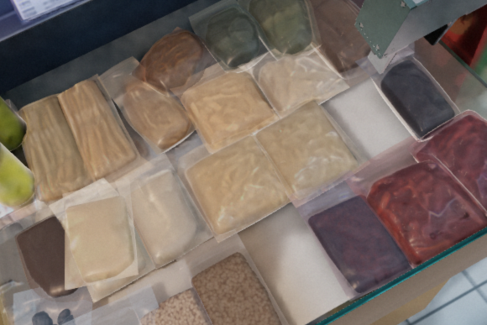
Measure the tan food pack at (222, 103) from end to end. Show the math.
Real span ≈ 11.0 cm
Edges: (194, 122), (256, 82)
Span in the image = √((256 - 194)² + (122 - 82)²) = 74 px
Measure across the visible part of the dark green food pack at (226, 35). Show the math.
Real span ≈ 8.5 cm
Edges: (208, 46), (255, 20)
Span in the image = √((255 - 208)² + (46 - 20)²) = 54 px
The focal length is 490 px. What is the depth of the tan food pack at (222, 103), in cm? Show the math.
Distance from the camera = focal length · real span / span in the image = 490 · 11.0 / 74 = 72.8 cm
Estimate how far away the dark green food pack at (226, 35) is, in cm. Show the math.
Distance from the camera = focal length · real span / span in the image = 490 · 8.5 / 54 = 77.1 cm
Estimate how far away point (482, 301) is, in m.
1.287
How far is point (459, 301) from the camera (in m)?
1.296
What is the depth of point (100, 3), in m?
0.808
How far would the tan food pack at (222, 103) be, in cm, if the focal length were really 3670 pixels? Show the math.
Distance from the camera = focal length · real span / span in the image = 3670 · 11.0 / 74 = 545.5 cm
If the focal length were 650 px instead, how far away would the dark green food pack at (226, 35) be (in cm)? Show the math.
Distance from the camera = focal length · real span / span in the image = 650 · 8.5 / 54 = 102.3 cm
